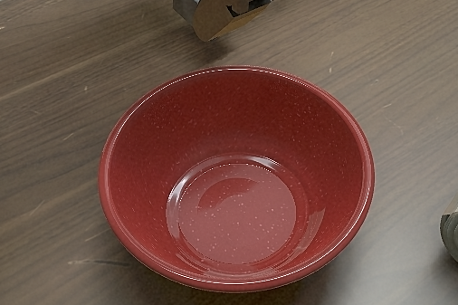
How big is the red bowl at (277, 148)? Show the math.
Physical size: about 15.9 cm
Edge pixels: (97, 179), (374, 179)
Size in pixels = 374 - 97 = 277 px
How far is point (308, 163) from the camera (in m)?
0.446
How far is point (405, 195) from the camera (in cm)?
44.4
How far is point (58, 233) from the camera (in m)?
0.427
